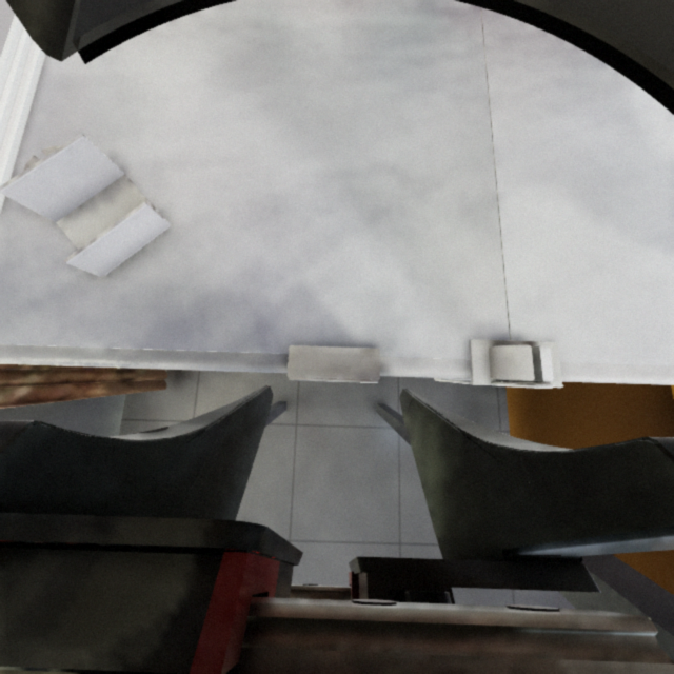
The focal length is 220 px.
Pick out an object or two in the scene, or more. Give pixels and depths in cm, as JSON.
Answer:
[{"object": "light grey clip", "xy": [348, 368], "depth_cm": 14.4}]

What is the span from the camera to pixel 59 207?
0.515ft

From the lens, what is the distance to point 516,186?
0.173 meters

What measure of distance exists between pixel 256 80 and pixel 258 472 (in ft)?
5.220

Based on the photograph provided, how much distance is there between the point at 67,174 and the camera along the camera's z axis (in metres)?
0.148

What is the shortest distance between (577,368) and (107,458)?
239 millimetres

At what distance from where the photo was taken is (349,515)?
1298 millimetres

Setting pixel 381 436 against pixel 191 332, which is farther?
pixel 381 436

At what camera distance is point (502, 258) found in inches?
6.47

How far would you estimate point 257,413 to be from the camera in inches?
4.85

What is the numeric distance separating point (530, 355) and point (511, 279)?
6.0cm

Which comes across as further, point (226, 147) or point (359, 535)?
point (359, 535)

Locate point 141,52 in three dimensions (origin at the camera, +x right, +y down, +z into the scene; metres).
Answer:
(-0.167, -0.243, 0.188)

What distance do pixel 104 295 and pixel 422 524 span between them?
1.742 metres

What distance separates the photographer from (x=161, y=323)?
15.3 cm

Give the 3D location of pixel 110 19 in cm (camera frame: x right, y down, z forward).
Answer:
(-0.9, -1.3, 0.9)

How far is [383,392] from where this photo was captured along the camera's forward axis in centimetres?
140.8

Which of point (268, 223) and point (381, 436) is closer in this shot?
point (268, 223)
